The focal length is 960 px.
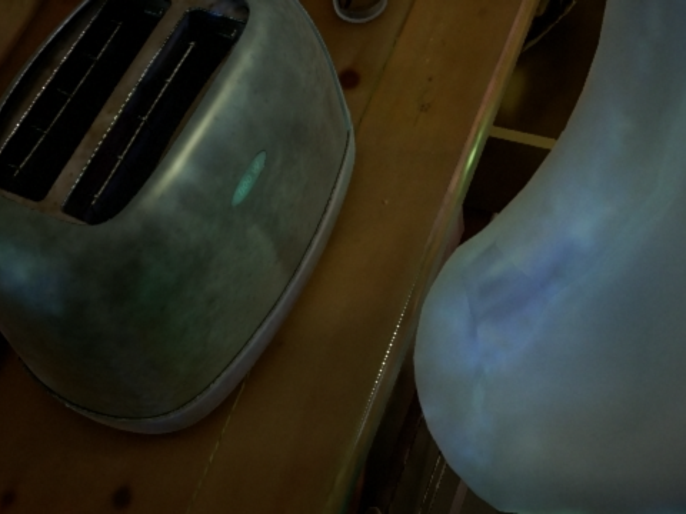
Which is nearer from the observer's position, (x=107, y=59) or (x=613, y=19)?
(x=613, y=19)

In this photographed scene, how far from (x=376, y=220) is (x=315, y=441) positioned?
0.528ft

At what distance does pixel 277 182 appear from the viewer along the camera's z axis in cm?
55.2

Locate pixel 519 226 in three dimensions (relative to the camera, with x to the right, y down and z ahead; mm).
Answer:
(56, -10, 306)

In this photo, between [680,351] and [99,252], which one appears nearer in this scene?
[680,351]

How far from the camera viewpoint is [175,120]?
579 millimetres

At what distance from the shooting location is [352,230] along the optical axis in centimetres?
66.7

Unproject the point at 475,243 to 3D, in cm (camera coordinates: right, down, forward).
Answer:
(4.4, -0.5, 32.6)

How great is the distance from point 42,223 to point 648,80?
318 millimetres

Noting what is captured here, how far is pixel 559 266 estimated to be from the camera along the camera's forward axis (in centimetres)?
28.7

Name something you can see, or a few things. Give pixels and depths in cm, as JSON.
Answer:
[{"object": "silver toaster", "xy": [170, 173], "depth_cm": 48.5}]

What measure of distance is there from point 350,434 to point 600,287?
34.4cm

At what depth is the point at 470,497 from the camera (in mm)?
1453

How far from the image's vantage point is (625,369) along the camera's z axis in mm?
280

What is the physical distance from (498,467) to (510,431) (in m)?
0.01

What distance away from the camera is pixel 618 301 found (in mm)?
276

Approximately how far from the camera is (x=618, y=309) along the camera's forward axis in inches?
10.87

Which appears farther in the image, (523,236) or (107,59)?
(107,59)
